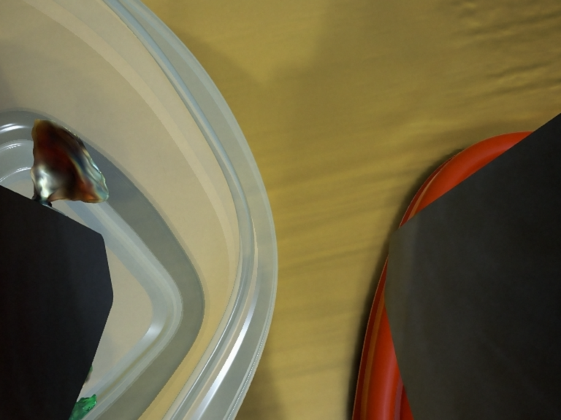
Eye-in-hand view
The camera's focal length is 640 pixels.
<question>depth from camera for point column 253, row 383
Answer in centimeters. Digits only.</question>
<answer>15.7</answer>
<question>Report the depth value at point column 23, row 367. Answer in centimeters. Digits only.</question>
<answer>6.3</answer>
<question>If I'm looking through this camera, how far away is the wrapped candy near column 66, row 162, in centimeters? Digits only.</question>
<answer>15.3</answer>
<question>What depth would a depth sensor at the camera report for point column 396, row 401, in centimeters? Digits only.</question>
<answer>15.2</answer>
<question>Please report the distance between the lens and point column 287, row 198. Answer in centimeters. Digits only.</question>
<answer>17.0</answer>
<question>farther from camera: point column 374, row 257 or point column 431, row 224?</question>
<answer>point column 374, row 257</answer>
